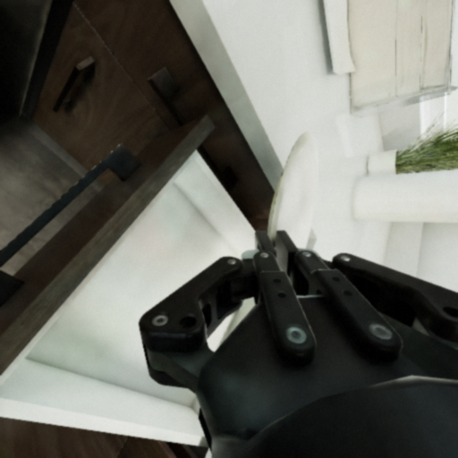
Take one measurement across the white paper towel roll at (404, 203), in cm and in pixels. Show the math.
Actual span: about 11.6 cm
Edge pixels: (404, 173), (404, 221)
Apparent span = 221 - 173 = 48 px
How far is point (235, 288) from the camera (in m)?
0.115
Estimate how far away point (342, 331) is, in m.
0.076
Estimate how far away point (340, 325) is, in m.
0.079
